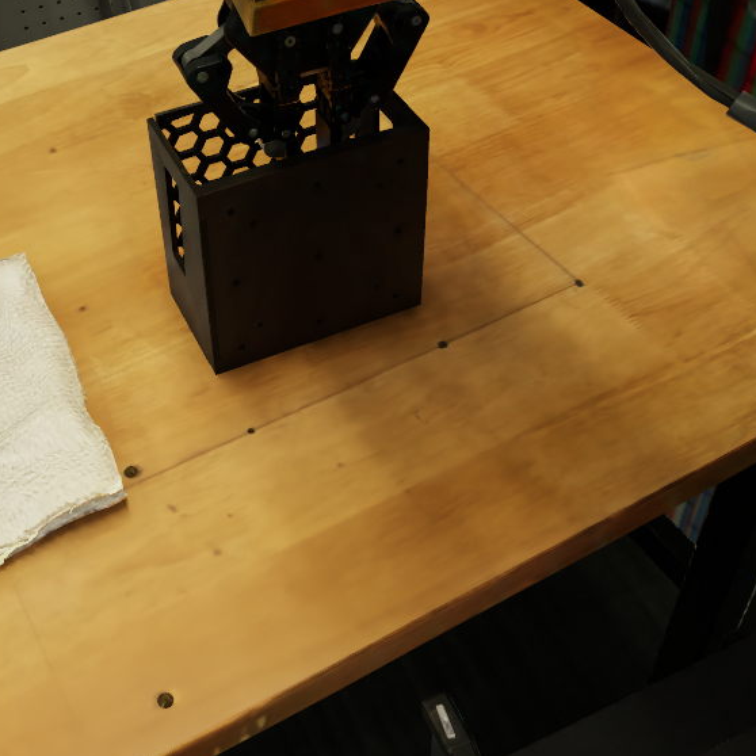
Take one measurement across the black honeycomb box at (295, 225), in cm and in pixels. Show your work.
Physical size ≈ 15.2 cm
Endpoints: (164, 244), (426, 207)
Size in pixels = √((426 - 164)² + (244 - 207)²) = 265 px
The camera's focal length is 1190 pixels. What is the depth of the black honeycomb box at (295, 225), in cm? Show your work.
Distance = focal length × physical size / size in pixels = 1190 × 15.2 / 265 = 68.3 cm
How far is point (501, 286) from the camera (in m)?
0.73
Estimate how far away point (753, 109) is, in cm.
34.3
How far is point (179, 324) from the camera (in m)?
0.72
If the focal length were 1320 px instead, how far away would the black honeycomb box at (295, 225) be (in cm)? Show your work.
Distance = focal length × physical size / size in pixels = 1320 × 15.2 / 265 = 75.7 cm
